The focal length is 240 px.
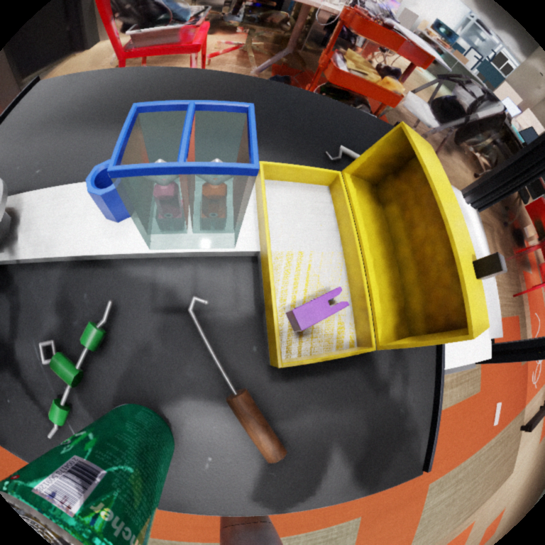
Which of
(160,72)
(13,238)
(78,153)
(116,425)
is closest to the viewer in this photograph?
(116,425)

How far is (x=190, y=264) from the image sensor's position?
0.171 m

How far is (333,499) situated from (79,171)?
37.9cm

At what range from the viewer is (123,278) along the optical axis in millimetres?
155

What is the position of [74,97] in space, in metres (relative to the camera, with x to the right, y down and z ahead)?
(-0.266, -0.235, 0.184)

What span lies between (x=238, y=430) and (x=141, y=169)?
168mm

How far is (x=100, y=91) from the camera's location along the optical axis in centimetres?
19.5

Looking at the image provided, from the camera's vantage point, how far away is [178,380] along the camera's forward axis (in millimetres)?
146

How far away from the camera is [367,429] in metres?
0.167

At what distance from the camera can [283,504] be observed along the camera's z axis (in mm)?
132

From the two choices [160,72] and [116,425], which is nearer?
[116,425]

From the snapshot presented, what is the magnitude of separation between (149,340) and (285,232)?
128mm

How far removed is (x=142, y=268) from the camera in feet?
0.526

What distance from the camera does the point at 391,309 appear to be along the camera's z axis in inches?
6.58

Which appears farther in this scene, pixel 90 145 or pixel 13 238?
pixel 90 145

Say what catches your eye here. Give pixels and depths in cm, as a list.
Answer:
- rod [61, 367]: 11.1 cm
- purple forked block [306, 313]: 15.3 cm
- gaff [276, 453]: 13.2 cm

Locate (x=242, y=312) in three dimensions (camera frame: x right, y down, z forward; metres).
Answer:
(-0.022, 0.029, 0.171)

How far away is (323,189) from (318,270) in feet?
0.254
